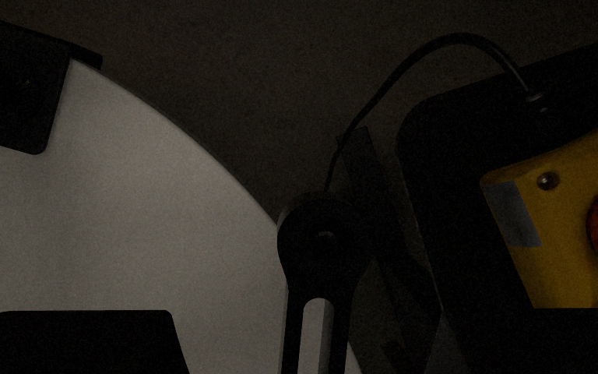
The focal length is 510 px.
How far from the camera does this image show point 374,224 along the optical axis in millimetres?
1036

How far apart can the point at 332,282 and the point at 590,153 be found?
5.36 inches

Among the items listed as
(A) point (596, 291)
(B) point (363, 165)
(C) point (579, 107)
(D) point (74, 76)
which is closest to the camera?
(A) point (596, 291)

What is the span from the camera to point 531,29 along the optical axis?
3.501 feet

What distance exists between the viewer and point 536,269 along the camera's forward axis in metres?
0.224

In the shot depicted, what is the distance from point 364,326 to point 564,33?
752 millimetres

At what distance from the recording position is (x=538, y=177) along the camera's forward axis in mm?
216

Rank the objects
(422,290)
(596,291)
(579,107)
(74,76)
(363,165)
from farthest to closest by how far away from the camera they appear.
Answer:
(363,165) → (422,290) → (74,76) → (579,107) → (596,291)

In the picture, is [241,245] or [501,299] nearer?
[501,299]

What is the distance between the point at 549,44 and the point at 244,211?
94.6cm

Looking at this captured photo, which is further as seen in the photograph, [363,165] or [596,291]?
[363,165]

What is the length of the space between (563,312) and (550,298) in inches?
7.73

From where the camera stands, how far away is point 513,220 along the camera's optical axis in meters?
0.225

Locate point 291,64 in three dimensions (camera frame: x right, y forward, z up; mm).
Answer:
(-15, 1063, 255)

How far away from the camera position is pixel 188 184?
14.86 inches

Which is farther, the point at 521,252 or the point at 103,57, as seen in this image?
the point at 103,57

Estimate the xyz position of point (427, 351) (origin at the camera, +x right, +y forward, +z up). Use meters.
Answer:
(0.266, 1.061, -0.341)

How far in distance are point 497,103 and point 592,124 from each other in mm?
45

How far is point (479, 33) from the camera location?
1.065 metres

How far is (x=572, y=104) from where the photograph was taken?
263 mm

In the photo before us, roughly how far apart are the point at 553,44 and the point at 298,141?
57.2cm

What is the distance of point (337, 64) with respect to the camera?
41.92 inches

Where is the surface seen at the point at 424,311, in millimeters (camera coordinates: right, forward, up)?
(179, 725, -176)
